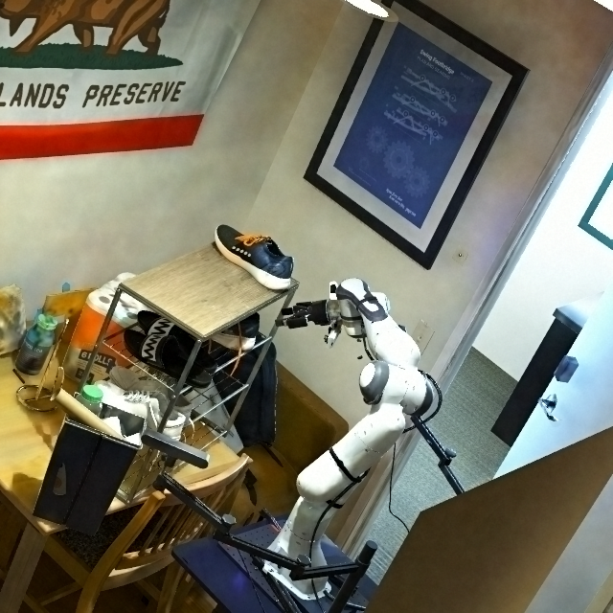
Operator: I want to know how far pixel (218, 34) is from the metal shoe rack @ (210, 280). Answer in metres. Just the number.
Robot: 0.93
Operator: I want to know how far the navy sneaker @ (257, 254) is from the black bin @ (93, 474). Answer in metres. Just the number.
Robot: 0.87
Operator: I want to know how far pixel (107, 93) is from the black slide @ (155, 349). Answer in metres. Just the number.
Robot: 0.89
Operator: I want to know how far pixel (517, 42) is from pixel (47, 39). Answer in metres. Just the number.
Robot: 1.57
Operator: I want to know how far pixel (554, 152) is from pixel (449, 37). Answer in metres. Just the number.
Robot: 0.56
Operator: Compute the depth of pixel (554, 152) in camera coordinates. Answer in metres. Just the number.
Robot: 4.61
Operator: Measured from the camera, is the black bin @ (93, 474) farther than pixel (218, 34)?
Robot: no
